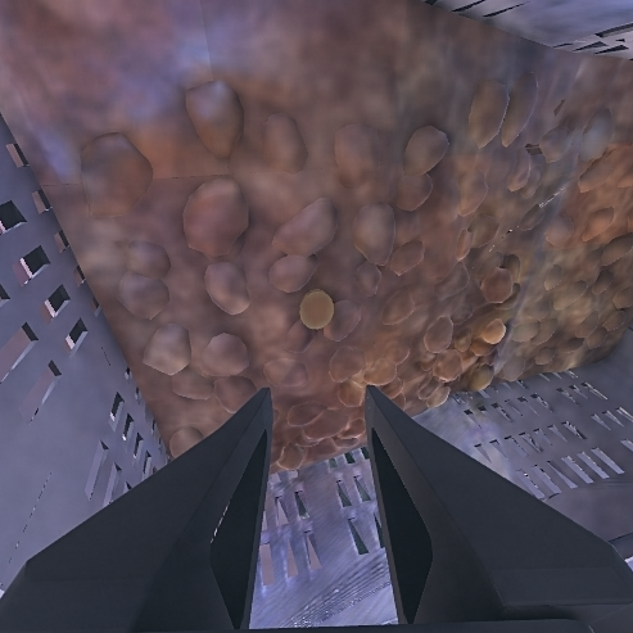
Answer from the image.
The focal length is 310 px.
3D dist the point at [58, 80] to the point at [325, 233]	12.0 cm
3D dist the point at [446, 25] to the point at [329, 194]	9.1 cm
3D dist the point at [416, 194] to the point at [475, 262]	10.3 cm
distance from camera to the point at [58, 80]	12.4 cm
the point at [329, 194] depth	16.7 cm
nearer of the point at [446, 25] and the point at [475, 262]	the point at [446, 25]
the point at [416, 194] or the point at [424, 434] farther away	the point at [416, 194]
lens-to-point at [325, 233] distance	17.0 cm
